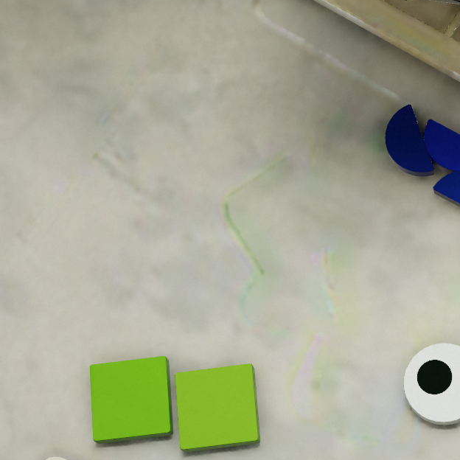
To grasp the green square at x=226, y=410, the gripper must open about 1 inch.
